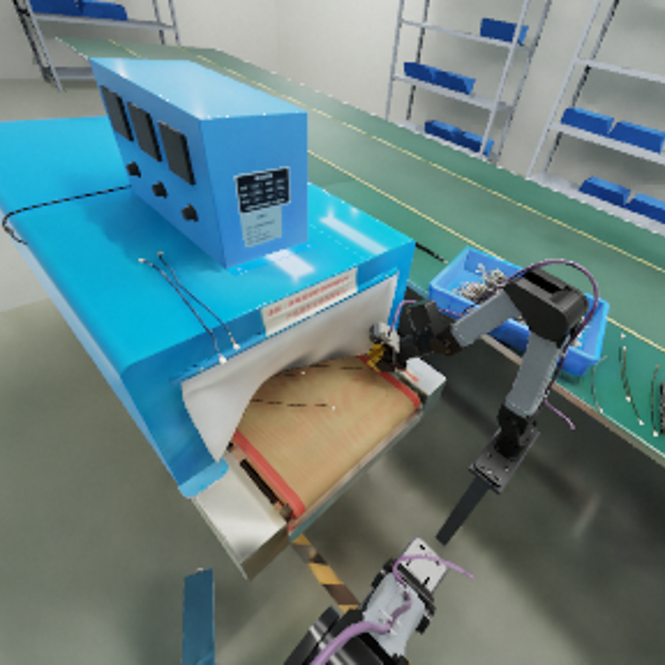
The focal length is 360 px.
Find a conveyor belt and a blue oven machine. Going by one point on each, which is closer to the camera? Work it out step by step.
Conveyor belt: at (301, 449), depth ≈ 76.8 cm
Blue oven machine: at (148, 160), depth ≈ 64.9 cm
Depths: 64.9 < 76.8
Closer to the camera: blue oven machine
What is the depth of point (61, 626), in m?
0.936
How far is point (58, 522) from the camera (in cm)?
110.1
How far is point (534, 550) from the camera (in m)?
1.247
